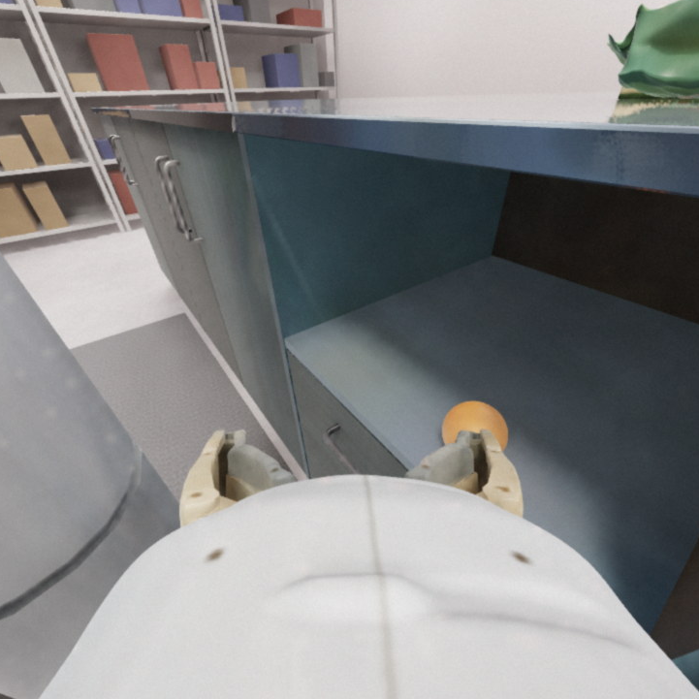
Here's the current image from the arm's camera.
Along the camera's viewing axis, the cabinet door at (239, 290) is 27 in out.
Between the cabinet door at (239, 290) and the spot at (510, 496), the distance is 27 in.
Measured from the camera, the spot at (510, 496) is 4 in away.
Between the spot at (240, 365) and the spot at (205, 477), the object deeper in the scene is the spot at (240, 365).
